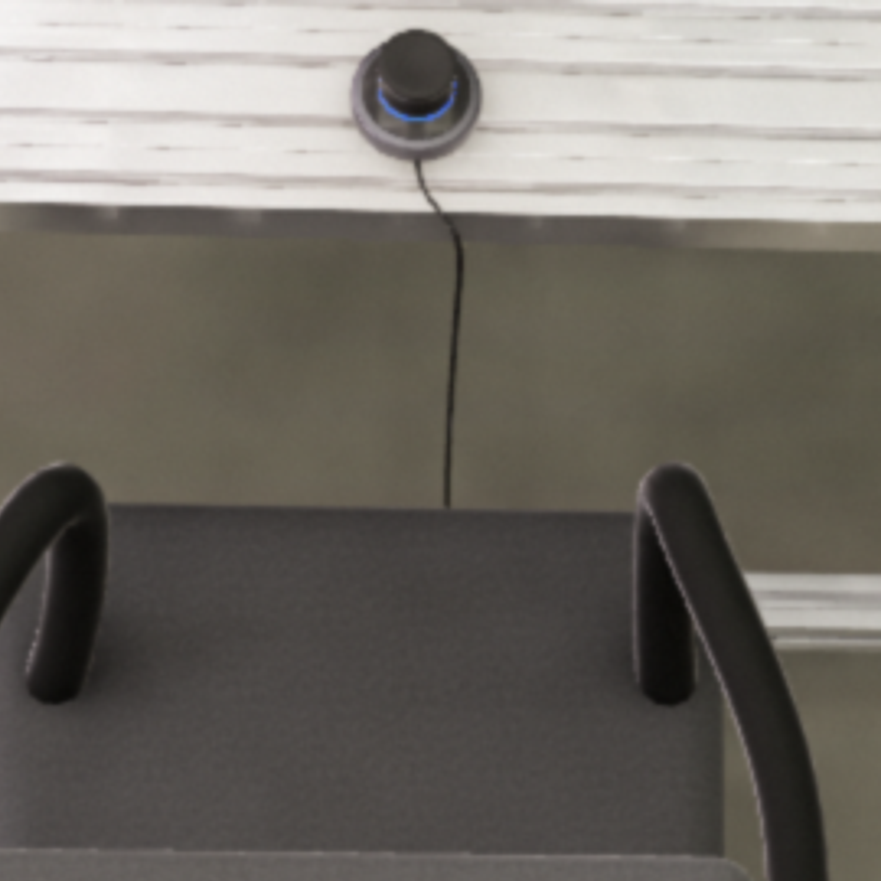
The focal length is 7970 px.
* **the control knob at pixel (393, 102) aperture needed (m):** 0.08
* **measured depth of the control knob at pixel (393, 102) (m):** 4.69
